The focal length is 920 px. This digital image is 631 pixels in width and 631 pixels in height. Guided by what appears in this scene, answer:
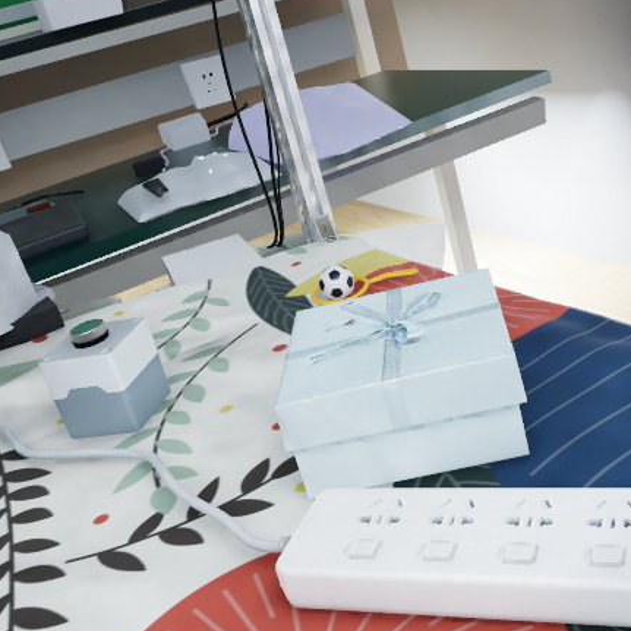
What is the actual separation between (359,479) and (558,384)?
0.162 meters

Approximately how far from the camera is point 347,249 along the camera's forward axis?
40.44 inches

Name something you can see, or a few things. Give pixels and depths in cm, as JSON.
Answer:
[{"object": "bag", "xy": [210, 172], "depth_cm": 143.0}, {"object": "white power strip", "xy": [460, 548], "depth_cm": 46.4}, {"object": "light blue gift box", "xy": [359, 453], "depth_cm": 57.8}, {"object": "push button box", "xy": [98, 397], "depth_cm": 74.8}, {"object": "gift box lid", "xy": [404, 368], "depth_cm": 56.4}, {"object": "power strip cable", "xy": [95, 451], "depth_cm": 72.6}]

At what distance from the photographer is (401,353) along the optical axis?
0.584 meters

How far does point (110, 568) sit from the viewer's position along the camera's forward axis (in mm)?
590

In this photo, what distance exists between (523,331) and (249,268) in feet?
1.368

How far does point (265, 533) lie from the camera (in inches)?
22.71

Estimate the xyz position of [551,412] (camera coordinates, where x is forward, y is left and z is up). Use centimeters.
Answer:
(60.9, -15.8, -6.5)

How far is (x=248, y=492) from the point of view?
62.7 cm

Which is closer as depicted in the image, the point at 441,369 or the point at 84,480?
the point at 441,369

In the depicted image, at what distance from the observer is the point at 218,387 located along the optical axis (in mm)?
792

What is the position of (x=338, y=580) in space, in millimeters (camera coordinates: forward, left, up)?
(476, -12, -135)

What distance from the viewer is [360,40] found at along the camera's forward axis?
84.07 inches

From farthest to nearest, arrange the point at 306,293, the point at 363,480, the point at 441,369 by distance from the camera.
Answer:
the point at 306,293
the point at 363,480
the point at 441,369

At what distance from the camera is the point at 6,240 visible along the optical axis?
3.191 ft

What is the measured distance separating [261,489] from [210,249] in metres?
0.515

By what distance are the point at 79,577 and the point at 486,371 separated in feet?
0.932
